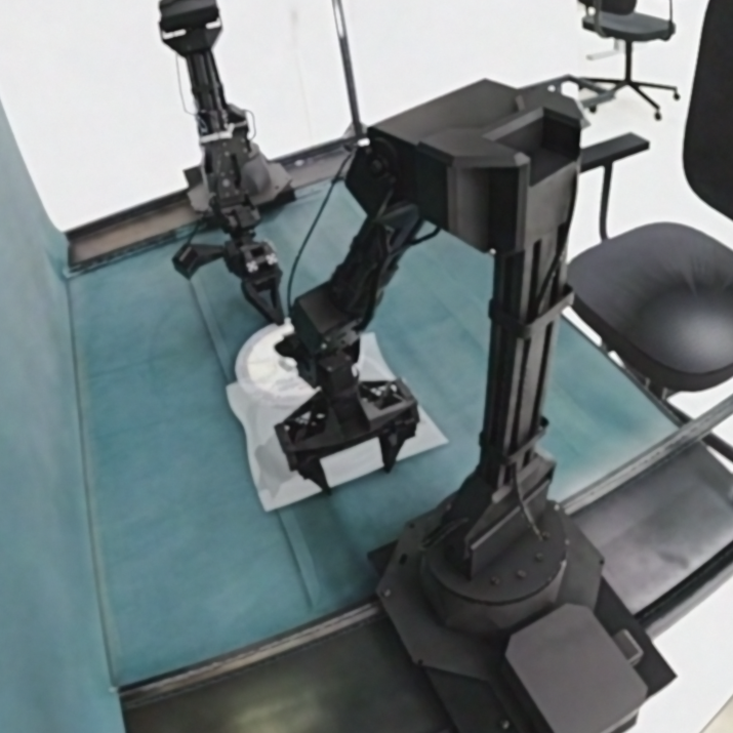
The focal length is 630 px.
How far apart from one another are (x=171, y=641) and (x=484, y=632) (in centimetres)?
31.4

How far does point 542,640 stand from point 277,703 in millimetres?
253

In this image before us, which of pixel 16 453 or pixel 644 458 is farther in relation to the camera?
pixel 644 458

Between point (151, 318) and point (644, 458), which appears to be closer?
point (644, 458)

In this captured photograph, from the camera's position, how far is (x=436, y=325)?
0.912 metres

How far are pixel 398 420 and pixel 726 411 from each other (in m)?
0.412

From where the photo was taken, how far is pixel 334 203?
120.6 cm

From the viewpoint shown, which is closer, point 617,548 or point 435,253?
point 617,548

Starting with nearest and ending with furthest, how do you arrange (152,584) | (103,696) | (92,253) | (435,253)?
(103,696) < (152,584) < (435,253) < (92,253)

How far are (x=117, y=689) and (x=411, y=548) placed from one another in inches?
12.79

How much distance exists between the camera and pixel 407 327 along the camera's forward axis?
91.7 centimetres

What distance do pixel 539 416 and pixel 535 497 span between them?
109 mm

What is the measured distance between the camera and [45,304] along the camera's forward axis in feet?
3.115

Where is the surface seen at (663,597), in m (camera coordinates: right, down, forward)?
(0.294, 0.234, 0.555)

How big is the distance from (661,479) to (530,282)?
1.554 ft

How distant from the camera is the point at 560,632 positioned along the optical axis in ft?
1.586

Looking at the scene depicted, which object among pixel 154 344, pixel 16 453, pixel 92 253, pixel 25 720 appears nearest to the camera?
pixel 25 720

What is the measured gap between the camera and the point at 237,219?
906mm

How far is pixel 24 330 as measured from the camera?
777 millimetres

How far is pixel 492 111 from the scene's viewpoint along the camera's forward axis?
292 millimetres

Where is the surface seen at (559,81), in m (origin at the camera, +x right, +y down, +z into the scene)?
(0.546, -0.755, 1.548)

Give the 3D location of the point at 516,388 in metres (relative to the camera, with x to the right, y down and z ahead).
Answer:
(0.087, 0.014, 0.362)

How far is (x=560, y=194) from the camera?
284 millimetres
